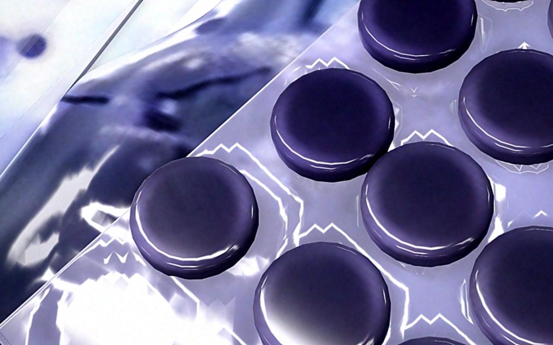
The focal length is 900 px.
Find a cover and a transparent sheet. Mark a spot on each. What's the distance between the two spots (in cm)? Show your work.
Cover: pixel (338, 139), depth ≈ 33.2 cm
Transparent sheet: pixel (29, 119), depth ≈ 39.5 cm
Gap across the image ≈ 13.2 cm
Depth gap = 39.5 - 33.2 = 6.3 cm
Total distance = √(gap across the image² + depth gap²) = √(13.2² + 6.3²) = 14.6 cm
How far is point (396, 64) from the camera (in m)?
0.350
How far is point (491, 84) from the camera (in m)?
0.336
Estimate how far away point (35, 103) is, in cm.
39.8
